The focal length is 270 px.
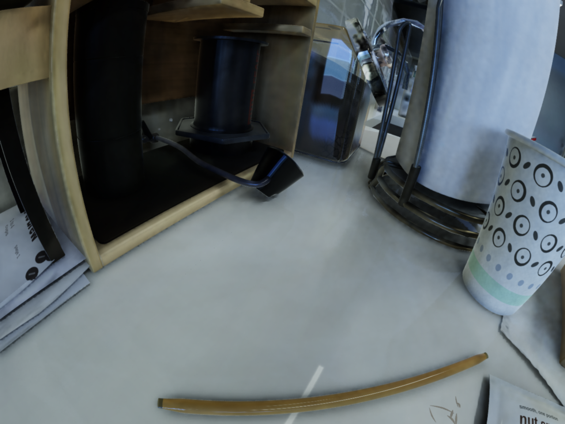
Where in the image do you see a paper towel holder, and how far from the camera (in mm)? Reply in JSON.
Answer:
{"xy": [438, 199], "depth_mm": 210}

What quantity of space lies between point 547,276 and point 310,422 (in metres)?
0.17

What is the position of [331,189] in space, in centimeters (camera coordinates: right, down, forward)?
(4.9, -2.3, 26.2)

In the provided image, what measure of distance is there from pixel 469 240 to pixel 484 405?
177 millimetres

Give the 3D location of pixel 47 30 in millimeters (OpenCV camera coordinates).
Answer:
(-93, -72, 58)

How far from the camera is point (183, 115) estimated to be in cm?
29.3

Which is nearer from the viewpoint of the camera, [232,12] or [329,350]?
[329,350]

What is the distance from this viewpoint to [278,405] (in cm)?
8.1

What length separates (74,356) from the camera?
8.0 cm

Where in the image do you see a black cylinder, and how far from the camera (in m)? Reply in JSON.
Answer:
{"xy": [107, 56], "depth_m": 0.118}

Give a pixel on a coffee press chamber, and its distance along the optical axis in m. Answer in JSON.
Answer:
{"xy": [216, 102], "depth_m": 0.235}

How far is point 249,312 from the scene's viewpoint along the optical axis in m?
0.12

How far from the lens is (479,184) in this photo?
0.18 meters

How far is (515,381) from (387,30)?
5.233 ft

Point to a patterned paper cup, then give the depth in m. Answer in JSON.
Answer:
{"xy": [511, 240], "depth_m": 0.119}

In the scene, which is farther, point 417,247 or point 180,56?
point 180,56

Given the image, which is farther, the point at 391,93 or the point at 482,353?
the point at 391,93

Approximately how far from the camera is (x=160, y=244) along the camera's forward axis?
0.15m

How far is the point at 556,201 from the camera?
0.09 metres

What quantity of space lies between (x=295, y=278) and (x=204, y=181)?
0.369ft

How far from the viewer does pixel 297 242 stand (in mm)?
180
